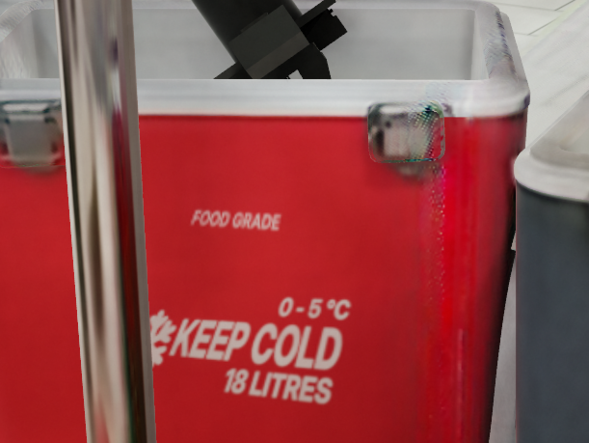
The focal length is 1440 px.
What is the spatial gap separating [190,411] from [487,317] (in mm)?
202

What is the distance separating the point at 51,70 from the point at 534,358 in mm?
469

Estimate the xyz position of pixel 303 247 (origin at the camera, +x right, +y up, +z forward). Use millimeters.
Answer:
(5, -16, 881)

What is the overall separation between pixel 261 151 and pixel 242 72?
12.0cm

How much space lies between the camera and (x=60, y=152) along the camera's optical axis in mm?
852

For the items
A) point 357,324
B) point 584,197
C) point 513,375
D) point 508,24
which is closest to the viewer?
point 584,197

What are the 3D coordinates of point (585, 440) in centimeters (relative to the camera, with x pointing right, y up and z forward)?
(15.6, -11.7, 76.9)

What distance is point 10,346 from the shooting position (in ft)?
3.026

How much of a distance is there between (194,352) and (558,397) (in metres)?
0.253

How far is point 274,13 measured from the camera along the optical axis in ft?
2.925

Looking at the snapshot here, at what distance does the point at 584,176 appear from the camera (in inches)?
28.26

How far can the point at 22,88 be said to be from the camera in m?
0.859

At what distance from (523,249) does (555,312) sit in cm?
3.6

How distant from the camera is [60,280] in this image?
90.1 centimetres

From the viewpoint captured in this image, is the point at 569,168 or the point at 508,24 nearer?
the point at 569,168

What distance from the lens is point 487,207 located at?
0.863 m

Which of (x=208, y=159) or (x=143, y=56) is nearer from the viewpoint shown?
(x=208, y=159)

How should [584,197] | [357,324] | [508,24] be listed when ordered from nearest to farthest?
[584,197] < [357,324] < [508,24]

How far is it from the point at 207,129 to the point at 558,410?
262 millimetres

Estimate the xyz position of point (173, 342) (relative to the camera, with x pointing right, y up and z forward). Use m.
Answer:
(-0.077, -0.076, 0.913)

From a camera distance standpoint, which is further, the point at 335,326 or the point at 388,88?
the point at 335,326

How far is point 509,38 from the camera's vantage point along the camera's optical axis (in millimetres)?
968

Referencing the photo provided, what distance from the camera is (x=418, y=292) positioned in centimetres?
88.8
